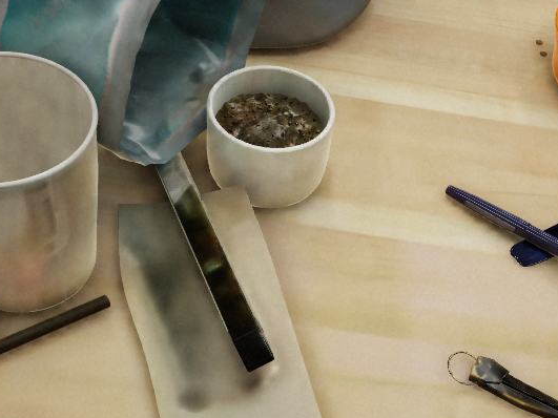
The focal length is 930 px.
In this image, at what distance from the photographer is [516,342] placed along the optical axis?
55.5 centimetres

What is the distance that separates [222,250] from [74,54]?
133mm

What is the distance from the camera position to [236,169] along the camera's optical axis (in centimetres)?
59.0

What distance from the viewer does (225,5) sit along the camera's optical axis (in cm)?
62.8

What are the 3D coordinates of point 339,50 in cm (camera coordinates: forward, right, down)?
(73.0, 4.7, -12.2)

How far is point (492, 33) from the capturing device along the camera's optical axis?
761mm

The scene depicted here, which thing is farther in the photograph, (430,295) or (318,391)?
(430,295)

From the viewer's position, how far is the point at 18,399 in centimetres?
51.1

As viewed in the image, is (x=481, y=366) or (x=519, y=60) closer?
(x=481, y=366)

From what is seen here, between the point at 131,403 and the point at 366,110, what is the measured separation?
0.287 metres

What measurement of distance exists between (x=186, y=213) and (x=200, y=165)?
0.250 ft

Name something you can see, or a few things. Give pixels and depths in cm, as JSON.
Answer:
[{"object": "dark purple pen", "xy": [510, 220], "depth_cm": 60.5}]

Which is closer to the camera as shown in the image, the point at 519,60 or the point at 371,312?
the point at 371,312

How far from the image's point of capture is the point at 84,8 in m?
0.503

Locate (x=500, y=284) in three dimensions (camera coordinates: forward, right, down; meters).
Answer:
(0.585, 0.141, 0.048)

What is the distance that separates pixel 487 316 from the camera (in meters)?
0.567

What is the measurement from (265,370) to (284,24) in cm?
29.0

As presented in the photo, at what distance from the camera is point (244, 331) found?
506 millimetres
